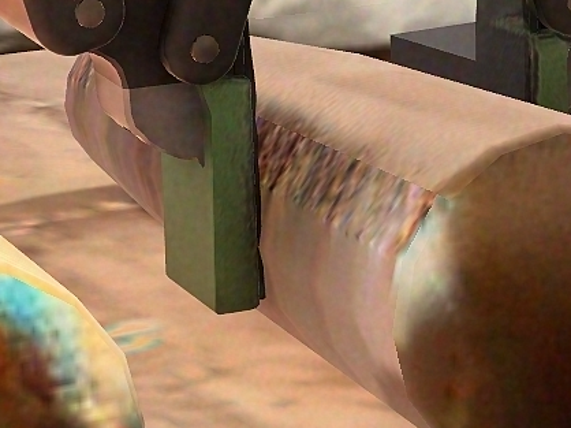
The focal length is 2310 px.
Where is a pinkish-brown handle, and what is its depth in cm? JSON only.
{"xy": [518, 349], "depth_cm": 32.3}
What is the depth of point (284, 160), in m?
0.364
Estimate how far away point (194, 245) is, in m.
0.371
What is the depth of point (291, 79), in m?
0.386
